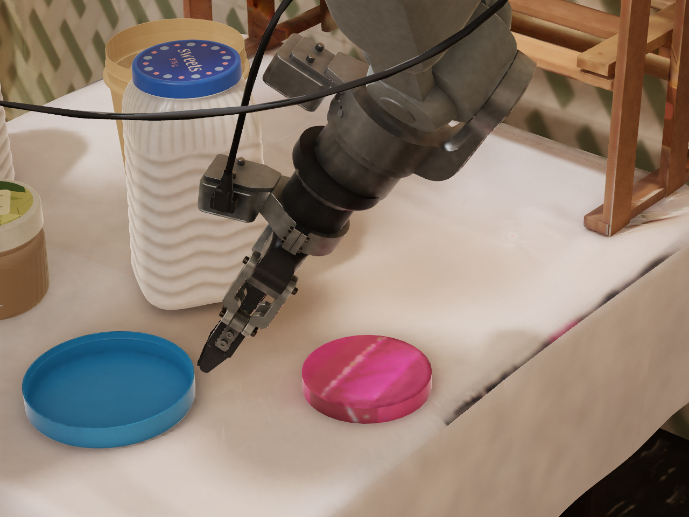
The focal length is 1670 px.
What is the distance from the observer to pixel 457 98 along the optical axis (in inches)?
40.86

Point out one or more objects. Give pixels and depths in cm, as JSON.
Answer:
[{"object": "blue container lid", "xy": [156, 385], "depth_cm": 129.4}, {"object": "blue jar lid", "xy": [173, 70], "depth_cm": 131.5}]

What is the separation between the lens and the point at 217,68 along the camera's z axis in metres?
1.317

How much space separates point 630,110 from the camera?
4.704 feet

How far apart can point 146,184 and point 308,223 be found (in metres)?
0.243

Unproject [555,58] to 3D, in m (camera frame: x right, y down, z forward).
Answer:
(0.185, -0.175, 1.460)

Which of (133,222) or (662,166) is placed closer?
(133,222)

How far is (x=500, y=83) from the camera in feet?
3.430

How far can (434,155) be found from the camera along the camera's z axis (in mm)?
1090

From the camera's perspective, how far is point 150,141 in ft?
4.285

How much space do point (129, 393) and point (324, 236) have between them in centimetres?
24.7

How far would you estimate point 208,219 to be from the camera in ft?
4.427

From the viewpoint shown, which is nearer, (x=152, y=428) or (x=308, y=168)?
(x=308, y=168)

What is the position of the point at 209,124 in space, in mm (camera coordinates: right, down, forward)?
(-106, -105, 1309)

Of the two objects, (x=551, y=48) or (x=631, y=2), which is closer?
(x=631, y=2)

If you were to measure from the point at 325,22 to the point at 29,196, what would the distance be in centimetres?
61.4

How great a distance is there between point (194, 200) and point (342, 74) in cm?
28.7

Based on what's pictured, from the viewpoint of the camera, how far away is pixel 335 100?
1095mm
